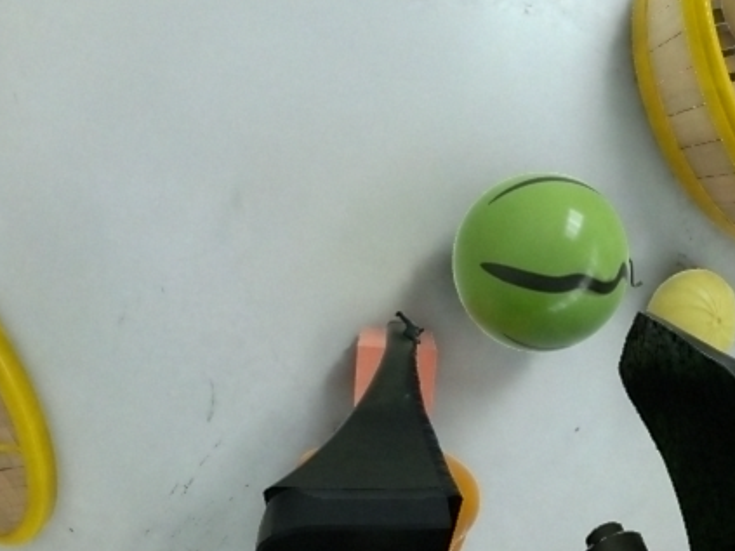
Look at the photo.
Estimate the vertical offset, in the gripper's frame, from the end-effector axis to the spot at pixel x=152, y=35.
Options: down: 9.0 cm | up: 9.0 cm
up: 9.0 cm
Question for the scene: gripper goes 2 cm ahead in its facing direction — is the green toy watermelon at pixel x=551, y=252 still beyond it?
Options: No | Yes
Yes
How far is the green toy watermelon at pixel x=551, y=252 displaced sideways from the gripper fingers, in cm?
right: 2.0 cm
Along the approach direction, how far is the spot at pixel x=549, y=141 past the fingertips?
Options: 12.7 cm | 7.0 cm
12.7 cm
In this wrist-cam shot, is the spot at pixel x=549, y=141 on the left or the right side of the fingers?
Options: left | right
right
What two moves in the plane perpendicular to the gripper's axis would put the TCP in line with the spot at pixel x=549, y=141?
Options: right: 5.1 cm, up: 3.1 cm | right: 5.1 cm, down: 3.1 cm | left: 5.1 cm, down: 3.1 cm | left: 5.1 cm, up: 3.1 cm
right: 5.1 cm, up: 3.1 cm
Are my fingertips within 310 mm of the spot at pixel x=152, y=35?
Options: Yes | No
Yes
